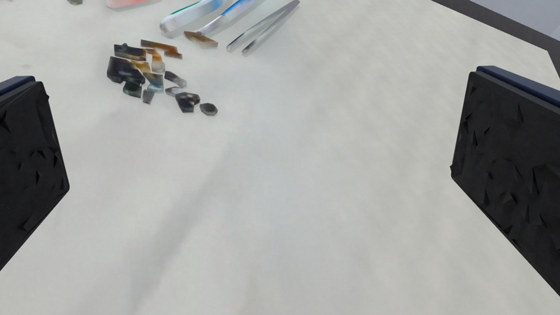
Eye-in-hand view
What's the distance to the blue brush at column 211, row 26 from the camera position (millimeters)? 307 mm
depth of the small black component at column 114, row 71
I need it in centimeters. 24.6 cm
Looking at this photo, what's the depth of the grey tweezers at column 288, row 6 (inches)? 14.7 in
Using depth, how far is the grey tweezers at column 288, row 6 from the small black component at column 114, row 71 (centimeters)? 18.6 cm
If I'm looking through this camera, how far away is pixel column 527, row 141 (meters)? 0.068 m
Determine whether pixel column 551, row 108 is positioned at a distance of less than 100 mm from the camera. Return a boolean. True
